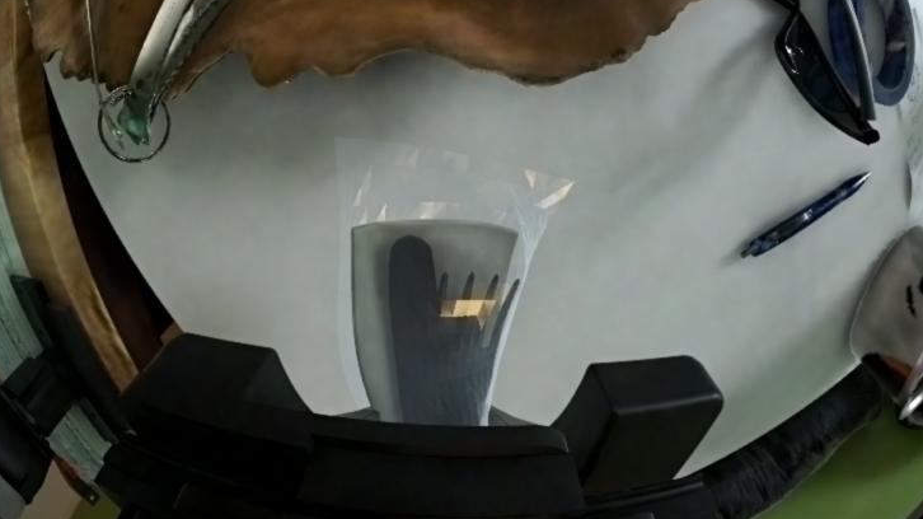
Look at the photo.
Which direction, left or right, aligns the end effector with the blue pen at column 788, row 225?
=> Right.
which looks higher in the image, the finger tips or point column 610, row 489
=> In the image, the finger tips appear higher than point column 610, row 489.
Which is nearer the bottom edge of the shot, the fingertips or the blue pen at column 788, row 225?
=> The fingertips are closer to the bottom edge than the blue pen at column 788, row 225.
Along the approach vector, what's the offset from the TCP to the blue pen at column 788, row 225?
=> It's 4.7 cm.
